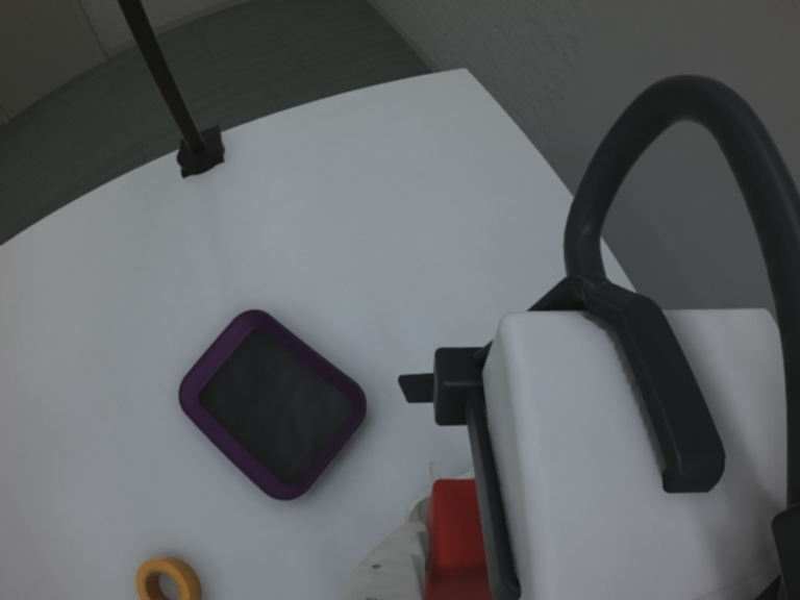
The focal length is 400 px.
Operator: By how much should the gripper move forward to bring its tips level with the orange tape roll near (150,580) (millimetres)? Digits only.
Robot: 92
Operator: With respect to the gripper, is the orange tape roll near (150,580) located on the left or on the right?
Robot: left
